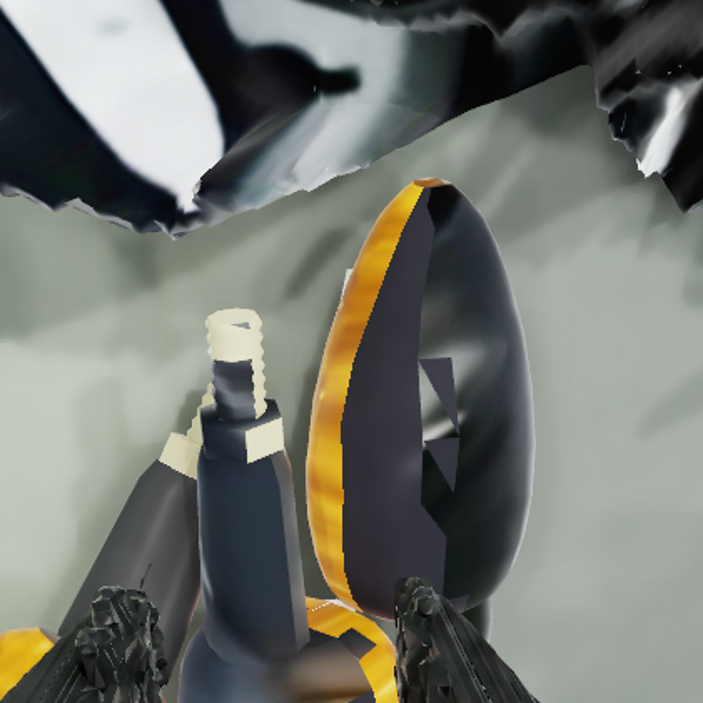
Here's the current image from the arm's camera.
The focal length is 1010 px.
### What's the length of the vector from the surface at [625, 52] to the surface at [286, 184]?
~61 mm.

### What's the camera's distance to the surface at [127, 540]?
~164 mm.

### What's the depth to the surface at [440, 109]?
~176 mm.

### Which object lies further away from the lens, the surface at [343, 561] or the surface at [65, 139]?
The surface at [343, 561].

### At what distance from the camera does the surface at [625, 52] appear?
~157 mm.

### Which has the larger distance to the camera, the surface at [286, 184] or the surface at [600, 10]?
The surface at [600, 10].

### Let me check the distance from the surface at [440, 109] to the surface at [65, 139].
~73 mm.

